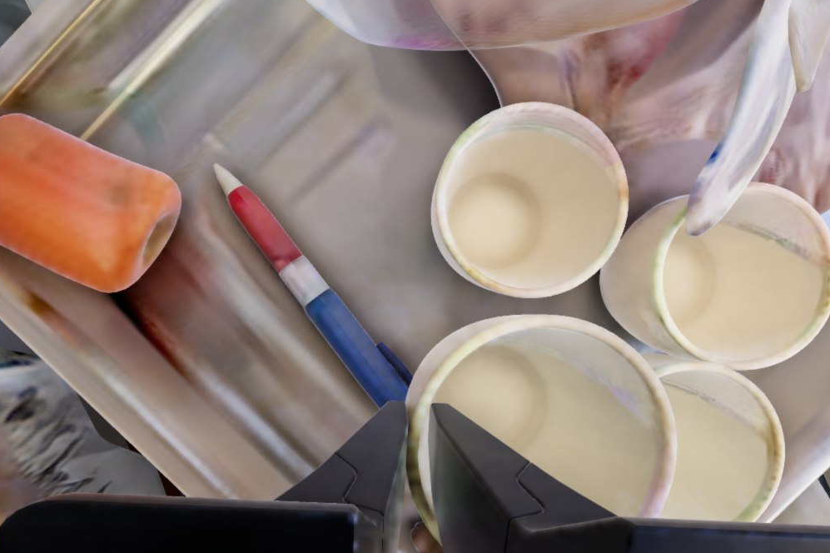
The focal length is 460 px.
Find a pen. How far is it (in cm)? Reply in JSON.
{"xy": [370, 373], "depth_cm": 17.3}
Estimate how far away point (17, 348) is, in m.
0.40
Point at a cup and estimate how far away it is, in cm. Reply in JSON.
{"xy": [544, 236], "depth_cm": 17.3}
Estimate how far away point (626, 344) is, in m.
0.09
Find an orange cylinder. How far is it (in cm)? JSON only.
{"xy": [91, 214], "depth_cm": 13.8}
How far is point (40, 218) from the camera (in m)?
0.14
